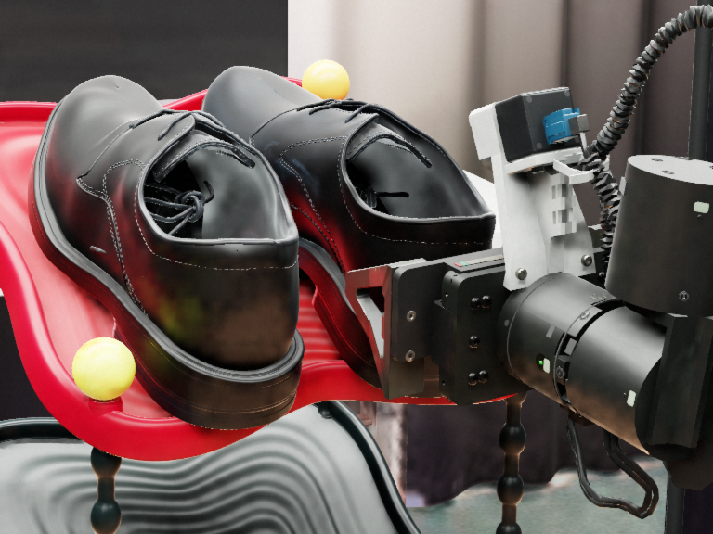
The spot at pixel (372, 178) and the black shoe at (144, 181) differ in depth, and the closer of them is the black shoe at (144, 181).
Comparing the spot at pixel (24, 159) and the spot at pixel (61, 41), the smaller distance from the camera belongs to the spot at pixel (24, 159).
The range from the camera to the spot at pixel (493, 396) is 90.3cm.
